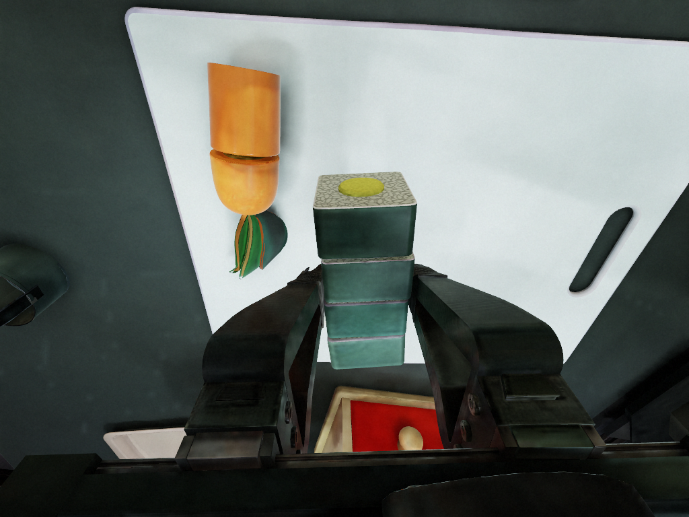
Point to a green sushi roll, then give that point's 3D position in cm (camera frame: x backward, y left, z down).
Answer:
(343, 204), at (-10.6, 0.0, -1.9)

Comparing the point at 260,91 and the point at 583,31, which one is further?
the point at 583,31

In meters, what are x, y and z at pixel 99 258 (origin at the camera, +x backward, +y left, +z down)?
(-0.243, 0.198, 0.000)

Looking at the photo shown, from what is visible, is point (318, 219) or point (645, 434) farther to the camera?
point (645, 434)

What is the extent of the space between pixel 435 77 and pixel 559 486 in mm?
191

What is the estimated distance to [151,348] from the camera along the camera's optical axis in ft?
0.986

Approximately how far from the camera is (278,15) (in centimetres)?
16.2

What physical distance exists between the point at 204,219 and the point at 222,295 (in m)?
0.072

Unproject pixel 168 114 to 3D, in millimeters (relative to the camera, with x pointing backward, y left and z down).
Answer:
(-181, 106, -87)

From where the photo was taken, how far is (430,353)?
111 mm

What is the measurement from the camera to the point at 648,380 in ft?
1.137

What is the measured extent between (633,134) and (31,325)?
19.95 inches

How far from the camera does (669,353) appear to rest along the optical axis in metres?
0.319

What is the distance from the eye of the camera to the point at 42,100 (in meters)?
0.182

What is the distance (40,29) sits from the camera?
6.44 inches

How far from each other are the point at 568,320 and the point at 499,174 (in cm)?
17.3

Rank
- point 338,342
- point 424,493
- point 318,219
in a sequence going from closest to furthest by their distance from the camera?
point 424,493 → point 318,219 → point 338,342

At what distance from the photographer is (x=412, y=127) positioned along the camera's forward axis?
0.188 meters

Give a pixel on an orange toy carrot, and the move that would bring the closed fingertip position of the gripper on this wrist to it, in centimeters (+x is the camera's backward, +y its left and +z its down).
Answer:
[245,198], offset (-2.5, 6.6, -3.9)
